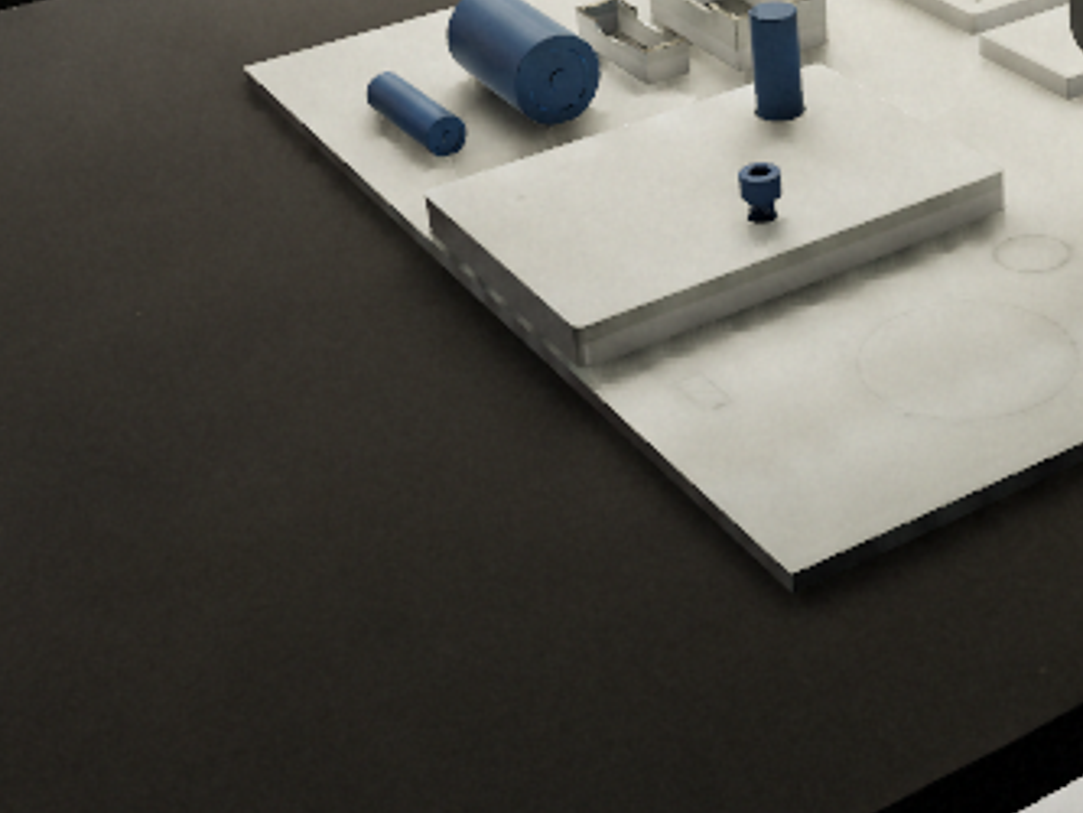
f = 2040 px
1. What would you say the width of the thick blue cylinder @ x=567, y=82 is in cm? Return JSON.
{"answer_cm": 3.2}
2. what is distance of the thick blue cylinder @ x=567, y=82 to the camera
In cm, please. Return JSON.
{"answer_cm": 70.3}
